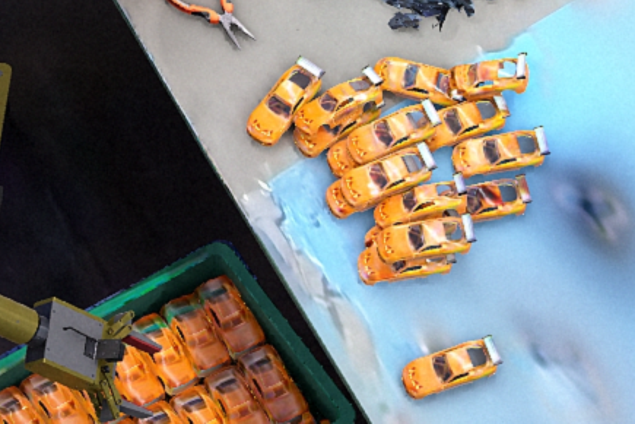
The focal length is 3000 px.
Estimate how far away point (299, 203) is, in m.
4.203
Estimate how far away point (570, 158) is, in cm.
426.8
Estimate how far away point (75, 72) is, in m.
5.025
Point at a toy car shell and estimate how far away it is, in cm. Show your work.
Location: (240, 334)
Edges: (209, 279), (250, 350)
Span in pixels = √((250 - 209)² + (350 - 279)²) = 82 px
True span ≈ 12.4 cm
Depth = focal length × true span / span in pixels = 3000 × 12.4 / 82 = 453.7 cm
